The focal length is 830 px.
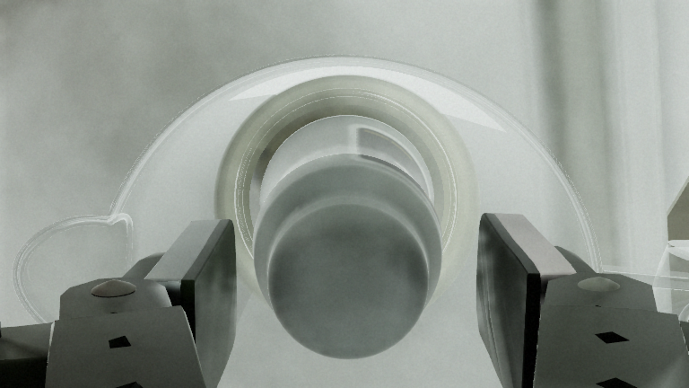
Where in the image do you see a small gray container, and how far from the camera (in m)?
(317, 193), 0.152 m

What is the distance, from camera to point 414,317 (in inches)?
5.70

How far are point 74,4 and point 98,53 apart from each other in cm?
1.3

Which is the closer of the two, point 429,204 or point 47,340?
point 47,340

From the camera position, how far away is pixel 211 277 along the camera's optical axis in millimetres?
119

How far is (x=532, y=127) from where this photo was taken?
21.1cm

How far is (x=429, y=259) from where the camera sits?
0.154 m

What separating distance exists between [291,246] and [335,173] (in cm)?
2.0

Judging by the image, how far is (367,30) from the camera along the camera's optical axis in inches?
8.12

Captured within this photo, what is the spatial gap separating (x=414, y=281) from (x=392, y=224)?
0.034ft

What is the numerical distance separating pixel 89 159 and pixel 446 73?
0.308 feet

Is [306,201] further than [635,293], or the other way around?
[306,201]

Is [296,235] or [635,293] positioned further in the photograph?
[296,235]

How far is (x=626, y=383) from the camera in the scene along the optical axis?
0.206ft

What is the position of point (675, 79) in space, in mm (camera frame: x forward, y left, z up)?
(214, -85, 30)

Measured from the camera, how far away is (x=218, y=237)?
0.127 meters

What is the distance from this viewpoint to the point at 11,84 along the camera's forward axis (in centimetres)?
20.9

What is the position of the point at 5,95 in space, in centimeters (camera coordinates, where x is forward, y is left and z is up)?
(21.0, 8.6, 2.5)
